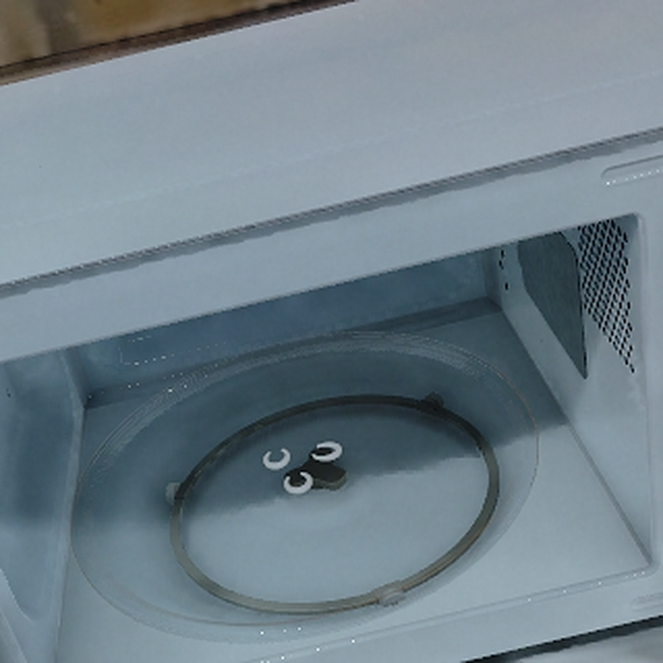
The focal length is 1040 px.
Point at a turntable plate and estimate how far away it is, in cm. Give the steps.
Position in the image: (409, 460)
Edge pixels: (72, 545), (536, 429)
Span in pixels = √((536 − 72)² + (545 − 429)²) = 478 px
Physical span ≈ 25.0 cm
Depth = focal length × physical span / span in pixels = 1040 × 25.0 / 478 = 54.4 cm
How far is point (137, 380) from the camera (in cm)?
68.4
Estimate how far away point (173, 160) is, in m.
0.425
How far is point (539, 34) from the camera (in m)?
0.465
